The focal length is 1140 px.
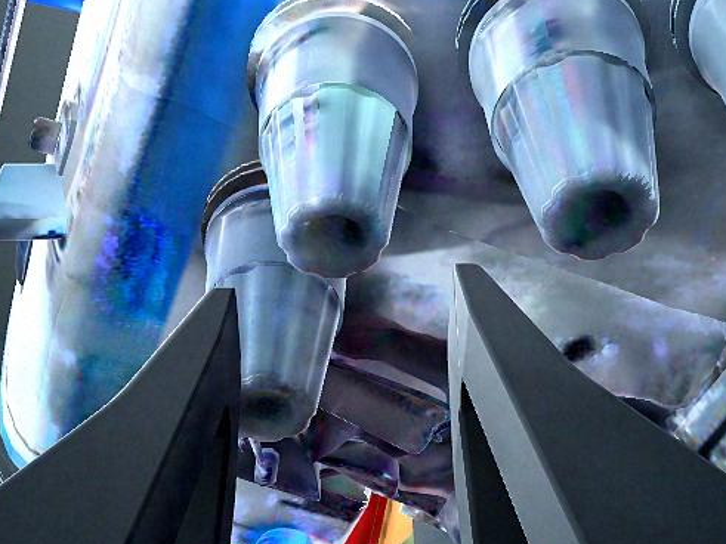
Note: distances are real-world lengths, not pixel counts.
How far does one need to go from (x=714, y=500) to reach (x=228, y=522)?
0.066m

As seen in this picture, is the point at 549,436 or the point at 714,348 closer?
the point at 549,436

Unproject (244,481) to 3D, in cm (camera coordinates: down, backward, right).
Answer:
(4.6, -24.8, -2.6)

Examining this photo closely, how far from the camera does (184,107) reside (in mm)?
194

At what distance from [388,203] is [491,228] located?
4.6cm

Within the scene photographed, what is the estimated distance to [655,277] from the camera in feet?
0.653

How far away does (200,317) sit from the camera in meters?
0.126

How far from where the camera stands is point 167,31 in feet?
0.605

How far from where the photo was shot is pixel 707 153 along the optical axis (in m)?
0.183

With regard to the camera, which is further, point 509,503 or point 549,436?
point 509,503

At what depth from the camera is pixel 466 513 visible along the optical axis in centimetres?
12.7

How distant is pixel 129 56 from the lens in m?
0.190

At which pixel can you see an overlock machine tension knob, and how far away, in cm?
(348, 181), 14.8 cm

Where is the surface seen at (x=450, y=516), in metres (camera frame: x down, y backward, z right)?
(0.051, -0.239, 0.018)

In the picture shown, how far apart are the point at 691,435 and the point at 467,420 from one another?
0.099 metres

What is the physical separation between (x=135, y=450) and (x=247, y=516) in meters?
0.166

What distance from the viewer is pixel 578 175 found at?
137 mm

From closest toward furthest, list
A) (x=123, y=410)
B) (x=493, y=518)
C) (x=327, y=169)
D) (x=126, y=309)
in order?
(x=123, y=410) < (x=493, y=518) < (x=327, y=169) < (x=126, y=309)
